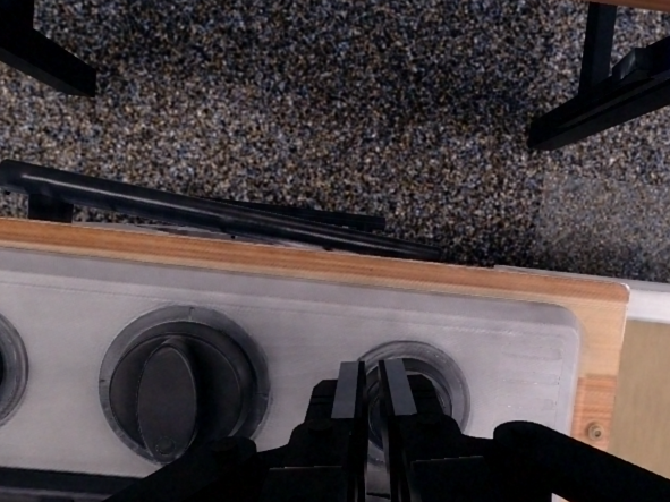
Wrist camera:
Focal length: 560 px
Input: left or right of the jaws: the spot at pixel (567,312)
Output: right
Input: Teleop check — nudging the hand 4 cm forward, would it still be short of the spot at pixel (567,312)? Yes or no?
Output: Yes
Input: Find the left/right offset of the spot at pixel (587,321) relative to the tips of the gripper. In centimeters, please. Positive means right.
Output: 9
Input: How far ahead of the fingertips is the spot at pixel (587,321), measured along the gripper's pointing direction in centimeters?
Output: 7
